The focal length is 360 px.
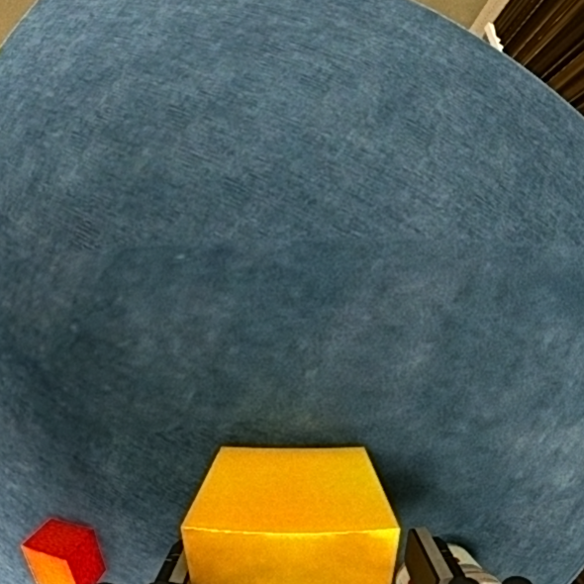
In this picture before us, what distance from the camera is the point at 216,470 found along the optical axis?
0.449ft

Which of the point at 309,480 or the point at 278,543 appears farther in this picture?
the point at 309,480

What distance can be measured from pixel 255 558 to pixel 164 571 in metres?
0.040

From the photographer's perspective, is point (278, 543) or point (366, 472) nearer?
point (278, 543)

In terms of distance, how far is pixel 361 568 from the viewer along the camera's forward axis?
0.305ft

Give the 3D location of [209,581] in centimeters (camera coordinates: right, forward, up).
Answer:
(-2.9, 9.4, -9.7)

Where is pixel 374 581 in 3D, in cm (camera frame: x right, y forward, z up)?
(2.7, 9.3, -9.6)

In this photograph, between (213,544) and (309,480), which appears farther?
(309,480)

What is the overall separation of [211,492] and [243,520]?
0.022m

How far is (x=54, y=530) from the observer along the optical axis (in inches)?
6.04

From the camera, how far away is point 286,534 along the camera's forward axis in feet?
0.308

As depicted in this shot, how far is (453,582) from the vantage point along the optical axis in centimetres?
8.6

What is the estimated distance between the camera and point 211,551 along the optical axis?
0.308 feet

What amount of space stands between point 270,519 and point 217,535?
0.018 meters

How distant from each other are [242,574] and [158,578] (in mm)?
33

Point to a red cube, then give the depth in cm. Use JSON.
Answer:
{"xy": [70, 566], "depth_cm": 13.1}

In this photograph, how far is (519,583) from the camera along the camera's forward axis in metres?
0.075

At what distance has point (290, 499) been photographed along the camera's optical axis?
0.378 ft
